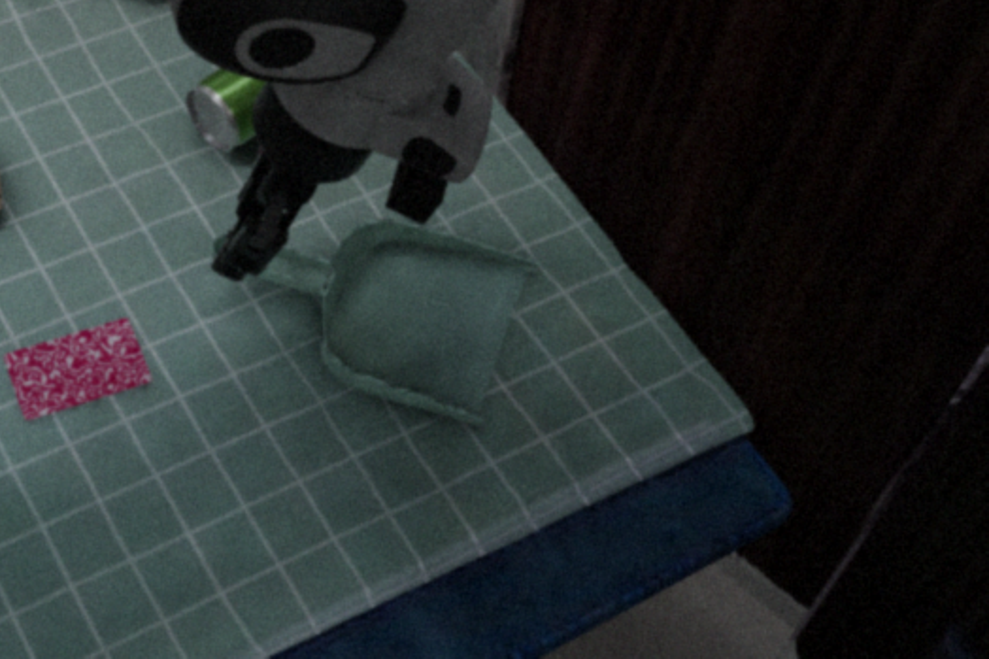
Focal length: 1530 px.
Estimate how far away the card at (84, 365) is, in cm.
99.7
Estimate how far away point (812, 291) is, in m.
1.300
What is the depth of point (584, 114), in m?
1.385
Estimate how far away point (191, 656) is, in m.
0.896
